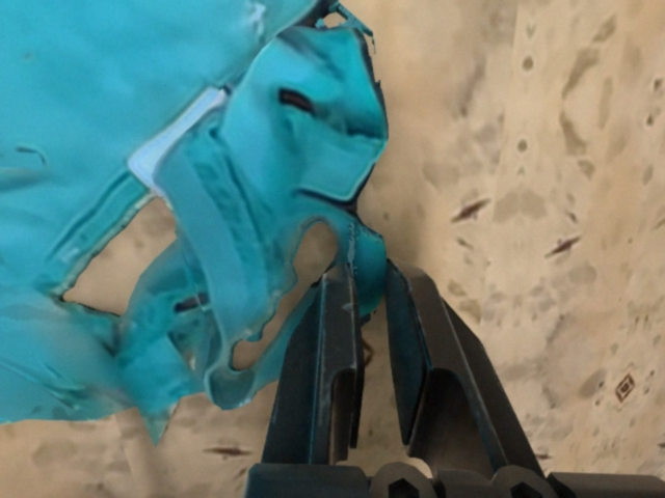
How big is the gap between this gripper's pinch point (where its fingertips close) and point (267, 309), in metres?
0.04

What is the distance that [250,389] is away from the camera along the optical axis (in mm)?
120

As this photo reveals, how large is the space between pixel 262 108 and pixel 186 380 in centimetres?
9.4

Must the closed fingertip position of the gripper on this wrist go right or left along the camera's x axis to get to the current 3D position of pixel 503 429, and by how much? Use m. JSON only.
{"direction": "right", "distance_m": 0.017}

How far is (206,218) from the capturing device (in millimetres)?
95

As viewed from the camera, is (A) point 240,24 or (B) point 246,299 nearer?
(A) point 240,24

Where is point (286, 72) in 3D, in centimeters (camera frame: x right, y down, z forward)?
(-1.2, -4.7, 8.7)

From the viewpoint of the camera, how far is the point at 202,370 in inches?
4.52

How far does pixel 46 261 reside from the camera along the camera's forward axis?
94 millimetres

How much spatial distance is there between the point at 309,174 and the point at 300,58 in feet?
0.10

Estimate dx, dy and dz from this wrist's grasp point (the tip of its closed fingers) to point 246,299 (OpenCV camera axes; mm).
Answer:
(-39, 12, 2)

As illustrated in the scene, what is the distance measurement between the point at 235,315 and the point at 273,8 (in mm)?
91

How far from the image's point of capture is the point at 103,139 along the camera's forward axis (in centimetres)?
8.8

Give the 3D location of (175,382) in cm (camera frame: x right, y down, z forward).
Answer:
(-5.5, 4.6, 11.4)

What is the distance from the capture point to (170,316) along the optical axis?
0.350 feet

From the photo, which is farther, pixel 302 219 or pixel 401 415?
pixel 302 219

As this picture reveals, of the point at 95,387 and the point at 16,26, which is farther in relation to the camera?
the point at 95,387

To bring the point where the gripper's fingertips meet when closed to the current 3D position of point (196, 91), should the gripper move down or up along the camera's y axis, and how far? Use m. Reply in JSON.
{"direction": "up", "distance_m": 0.048}

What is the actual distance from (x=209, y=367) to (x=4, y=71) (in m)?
0.10

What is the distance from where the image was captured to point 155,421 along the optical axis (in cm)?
11.7

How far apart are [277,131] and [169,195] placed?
0.03 meters

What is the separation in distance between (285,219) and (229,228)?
1.7cm

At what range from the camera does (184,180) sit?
0.289ft

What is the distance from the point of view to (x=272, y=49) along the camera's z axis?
0.09 m

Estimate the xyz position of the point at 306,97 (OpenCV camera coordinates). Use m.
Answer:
(-0.007, -0.041, 0.089)
